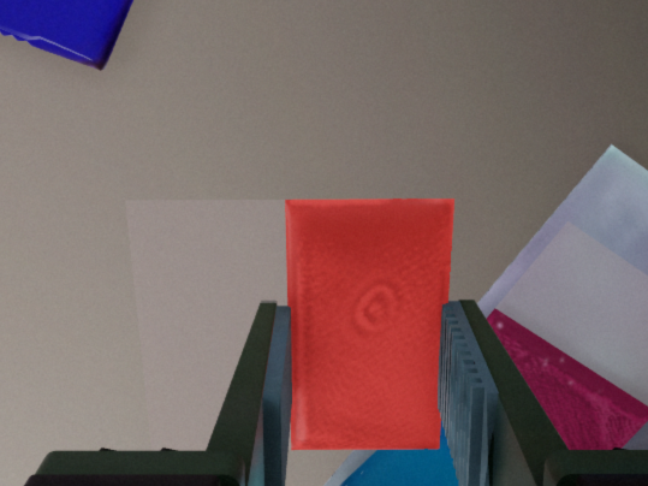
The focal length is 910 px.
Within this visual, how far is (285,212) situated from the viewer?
0.602 feet

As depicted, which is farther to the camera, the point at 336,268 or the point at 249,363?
the point at 336,268

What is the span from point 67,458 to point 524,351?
0.566 feet

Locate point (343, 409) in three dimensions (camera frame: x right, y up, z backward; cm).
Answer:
(0.4, -3.7, -20.2)

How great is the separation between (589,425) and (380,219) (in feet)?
0.416

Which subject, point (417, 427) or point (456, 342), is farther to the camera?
point (417, 427)

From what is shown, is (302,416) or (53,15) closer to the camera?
(302,416)

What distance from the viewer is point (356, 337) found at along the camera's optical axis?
0.636ft

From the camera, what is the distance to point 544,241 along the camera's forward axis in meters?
0.252

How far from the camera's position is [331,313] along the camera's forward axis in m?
0.191

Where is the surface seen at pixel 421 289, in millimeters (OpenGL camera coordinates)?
(20, -10, -189)

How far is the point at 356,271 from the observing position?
7.36 inches

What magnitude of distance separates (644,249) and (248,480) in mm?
167

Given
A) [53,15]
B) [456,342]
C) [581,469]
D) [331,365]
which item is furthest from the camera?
[53,15]

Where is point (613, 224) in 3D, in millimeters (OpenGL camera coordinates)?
(80, 5, -250)

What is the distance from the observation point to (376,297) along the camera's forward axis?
0.190m

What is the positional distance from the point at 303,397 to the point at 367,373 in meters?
0.015

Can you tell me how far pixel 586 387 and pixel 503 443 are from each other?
0.132 metres

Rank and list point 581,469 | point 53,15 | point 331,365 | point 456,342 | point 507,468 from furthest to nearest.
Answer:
1. point 53,15
2. point 331,365
3. point 456,342
4. point 507,468
5. point 581,469

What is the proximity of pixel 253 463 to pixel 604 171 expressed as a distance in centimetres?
15.1

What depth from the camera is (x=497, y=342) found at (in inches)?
6.71

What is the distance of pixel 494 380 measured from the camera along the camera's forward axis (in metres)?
0.154

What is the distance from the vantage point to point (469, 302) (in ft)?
0.631
